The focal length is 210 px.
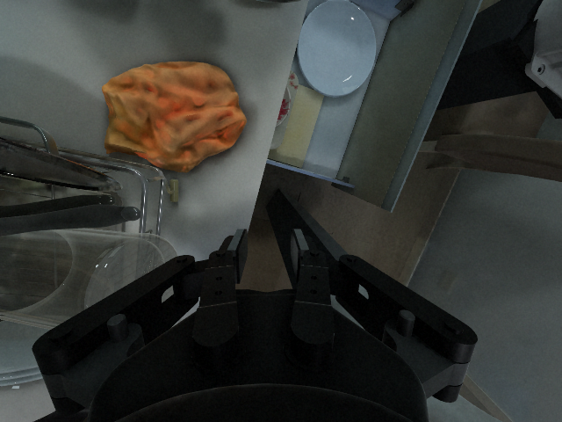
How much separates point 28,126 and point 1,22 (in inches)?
8.46

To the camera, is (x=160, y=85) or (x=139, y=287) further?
(x=160, y=85)

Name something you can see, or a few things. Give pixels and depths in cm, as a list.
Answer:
- metal pot lid (42, 163): 23.6 cm
- large white plate (325, 63): 69.9 cm
- pan (94, 216): 18.6 cm
- wire basket (91, 164): 22.9 cm
- orange cloth (200, 118): 31.3 cm

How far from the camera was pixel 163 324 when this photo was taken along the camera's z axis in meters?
0.092

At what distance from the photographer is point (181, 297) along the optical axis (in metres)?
0.106

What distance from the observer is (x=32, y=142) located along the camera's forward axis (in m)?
0.264

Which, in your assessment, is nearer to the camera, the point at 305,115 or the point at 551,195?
the point at 305,115

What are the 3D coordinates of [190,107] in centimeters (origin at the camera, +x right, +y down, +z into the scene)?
(-13.4, -15.3, 31.5)

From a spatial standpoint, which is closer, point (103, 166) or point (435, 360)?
point (435, 360)

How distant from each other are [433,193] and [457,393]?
68.44 inches

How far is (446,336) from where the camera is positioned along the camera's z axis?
0.066 meters

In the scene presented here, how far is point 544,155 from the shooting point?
611 millimetres

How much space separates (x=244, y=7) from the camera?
31.2cm

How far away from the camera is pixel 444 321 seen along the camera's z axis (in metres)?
0.069

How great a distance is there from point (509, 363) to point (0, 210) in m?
1.675

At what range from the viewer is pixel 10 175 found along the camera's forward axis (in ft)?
0.866

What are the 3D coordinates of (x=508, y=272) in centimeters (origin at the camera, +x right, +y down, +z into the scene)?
(110.8, 30.1, 103.6)

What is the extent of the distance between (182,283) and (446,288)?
5.436 ft
